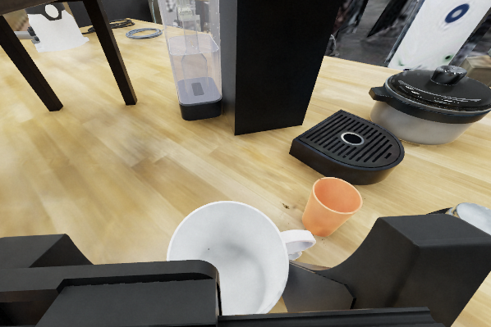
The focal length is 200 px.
How far is the orange cup near (337, 206) from where the picture was taken? A rough figure will do. Tell me briefly. The depth is 8 inches.
